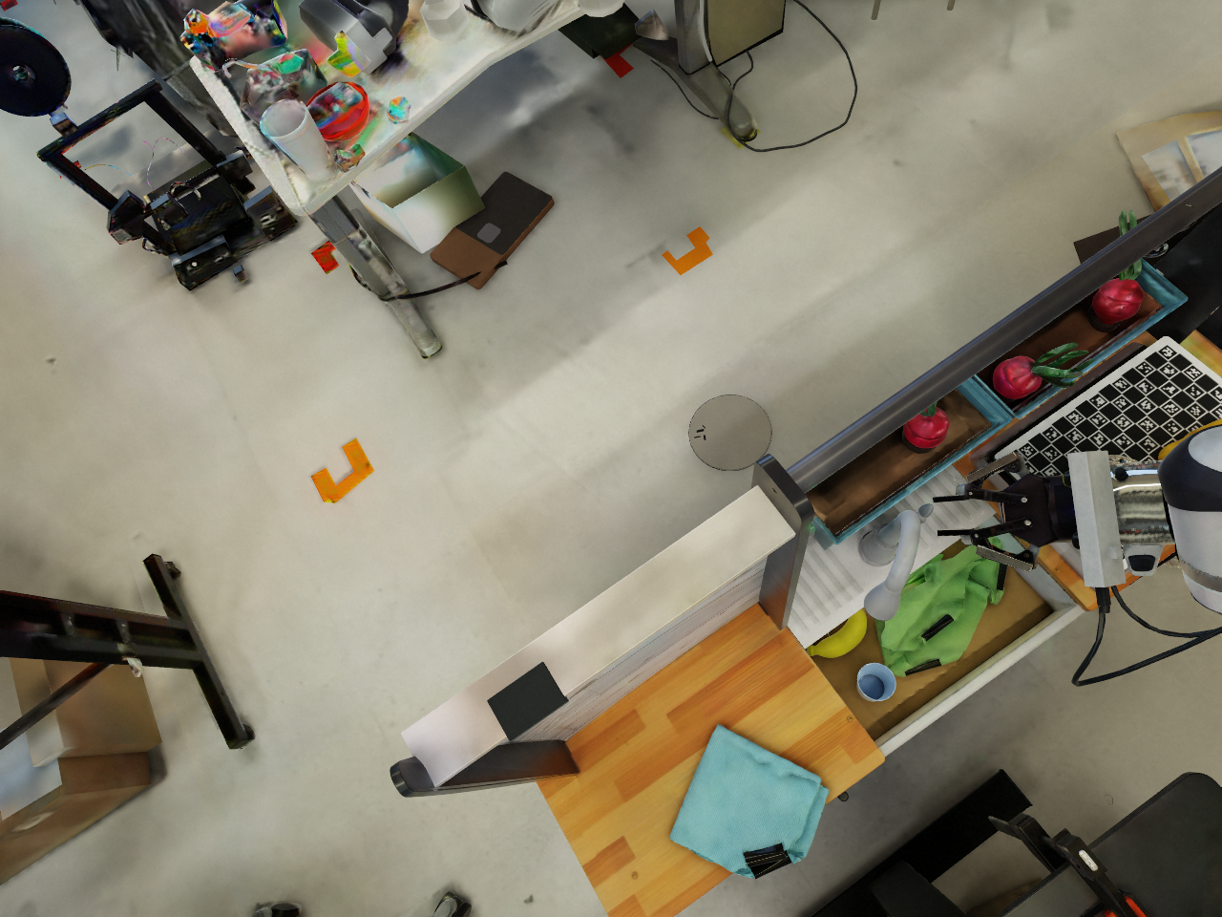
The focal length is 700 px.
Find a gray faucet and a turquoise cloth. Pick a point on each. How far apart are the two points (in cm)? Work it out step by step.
Gray faucet: pixel (878, 603), depth ≈ 79.1 cm
Turquoise cloth: pixel (762, 829), depth ≈ 85.5 cm
Gap in the image plane ≈ 31.3 cm
Depth gap = 85.5 - 79.1 = 6.4 cm
Distance = √(gap in the image plane² + depth gap²) = √(31.3² + 6.4²) = 31.9 cm
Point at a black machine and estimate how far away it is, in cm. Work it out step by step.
Location: (261, 217)
Opposite edges: (86, 196), (166, 99)
Size in the image = √((166 - 86)² + (196 - 99)²) = 126 px
Actual size ≈ 34.0 cm
Distance from the camera = focal length × actual size / size in the image = 700 × 34.0 / 126 = 188.9 cm
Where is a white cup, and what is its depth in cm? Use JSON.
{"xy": [306, 150], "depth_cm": 125.1}
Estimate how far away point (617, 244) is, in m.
1.893
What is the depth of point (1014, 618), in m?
0.978
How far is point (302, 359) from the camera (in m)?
1.936
